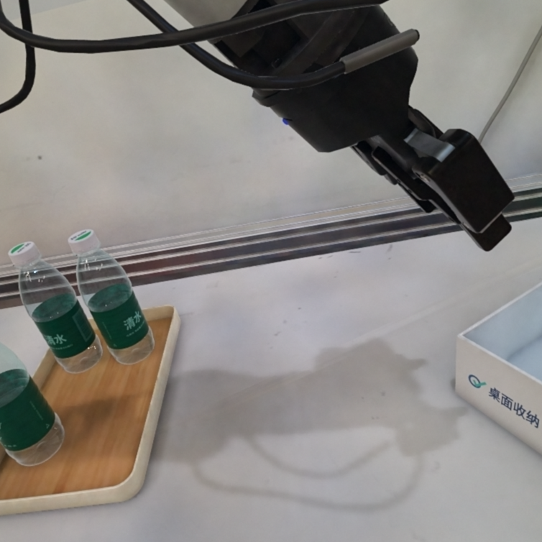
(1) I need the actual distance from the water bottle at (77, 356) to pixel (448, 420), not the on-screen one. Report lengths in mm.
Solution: 456 millimeters
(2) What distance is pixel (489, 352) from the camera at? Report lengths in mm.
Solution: Its depth is about 420 millimeters.
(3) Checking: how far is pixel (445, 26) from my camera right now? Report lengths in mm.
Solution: It's roughly 778 millimeters from the lens.
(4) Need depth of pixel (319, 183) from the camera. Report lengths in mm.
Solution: It's about 926 millimeters away.
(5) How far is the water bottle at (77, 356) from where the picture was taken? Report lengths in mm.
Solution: Approximately 606 millimeters.
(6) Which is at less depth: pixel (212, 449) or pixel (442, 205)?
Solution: The closer one is pixel (442, 205).
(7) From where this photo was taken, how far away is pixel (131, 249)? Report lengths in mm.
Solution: I'd estimate 948 millimeters.
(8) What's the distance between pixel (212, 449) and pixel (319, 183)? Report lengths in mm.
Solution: The distance is about 591 millimeters.
